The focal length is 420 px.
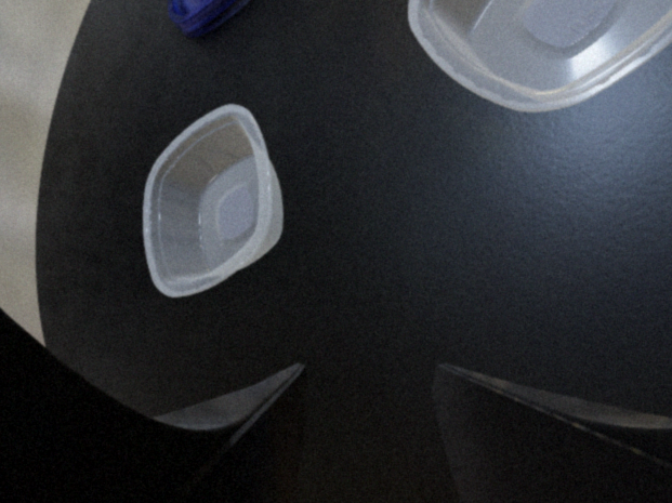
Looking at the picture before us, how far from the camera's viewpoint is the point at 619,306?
10.04 inches

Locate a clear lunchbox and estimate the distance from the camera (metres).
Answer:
(212, 161), 0.472 metres

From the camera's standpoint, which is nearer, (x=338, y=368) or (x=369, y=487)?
(x=369, y=487)

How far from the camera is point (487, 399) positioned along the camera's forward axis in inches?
3.04

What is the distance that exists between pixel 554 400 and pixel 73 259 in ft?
2.40

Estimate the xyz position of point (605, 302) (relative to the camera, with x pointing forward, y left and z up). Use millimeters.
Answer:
(260, -166, -31)

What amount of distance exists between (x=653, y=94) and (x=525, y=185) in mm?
90

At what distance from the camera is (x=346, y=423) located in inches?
13.42

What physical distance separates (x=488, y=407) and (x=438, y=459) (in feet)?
0.83

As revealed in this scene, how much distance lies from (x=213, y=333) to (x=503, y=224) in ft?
1.01

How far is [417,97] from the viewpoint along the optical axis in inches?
14.28

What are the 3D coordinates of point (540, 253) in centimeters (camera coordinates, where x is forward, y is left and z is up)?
(28.5, -13.9, -0.2)

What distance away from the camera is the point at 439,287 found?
0.32 m

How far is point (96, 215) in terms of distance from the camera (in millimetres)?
633

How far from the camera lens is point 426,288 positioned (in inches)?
12.80

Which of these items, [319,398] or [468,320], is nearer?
[468,320]

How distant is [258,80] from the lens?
485mm

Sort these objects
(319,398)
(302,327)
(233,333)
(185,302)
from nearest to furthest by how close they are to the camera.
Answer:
(319,398) < (302,327) < (233,333) < (185,302)
